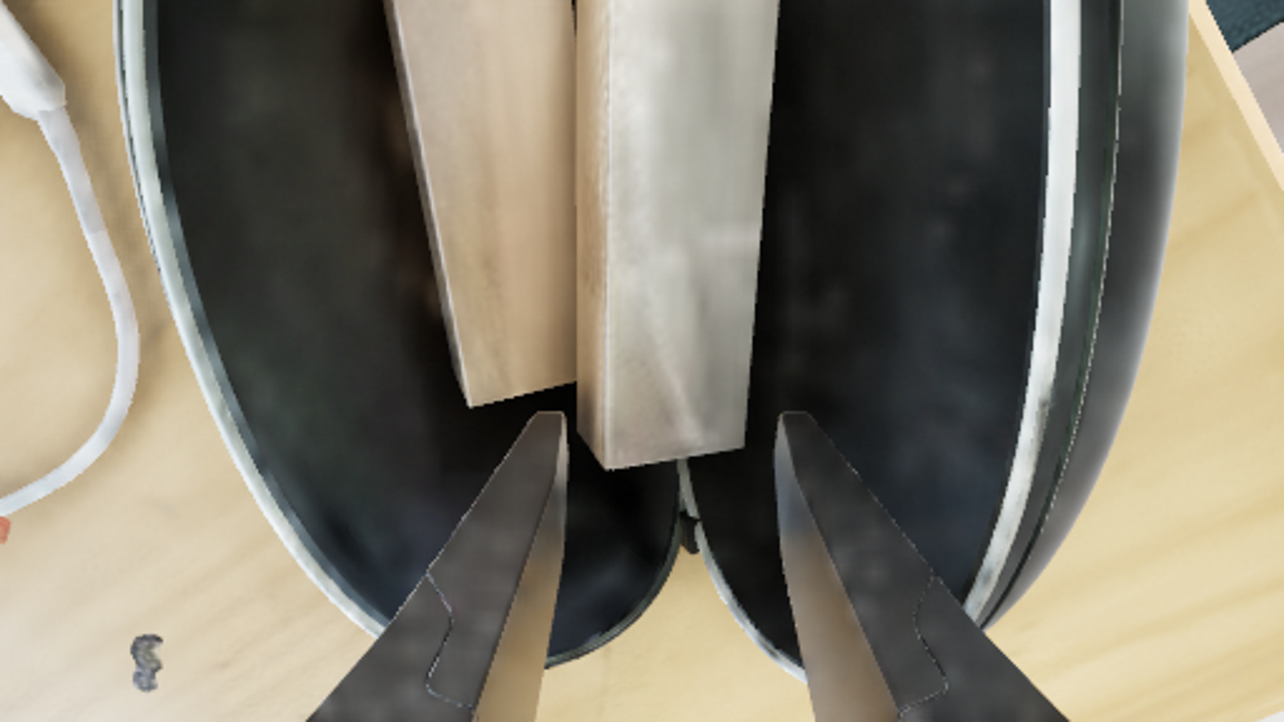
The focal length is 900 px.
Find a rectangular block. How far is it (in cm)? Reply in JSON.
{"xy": [678, 369], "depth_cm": 13.8}
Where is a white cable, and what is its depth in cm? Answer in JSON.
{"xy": [46, 91], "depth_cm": 14.8}
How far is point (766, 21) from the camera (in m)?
0.122
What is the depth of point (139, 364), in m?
0.180
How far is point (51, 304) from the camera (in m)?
0.175
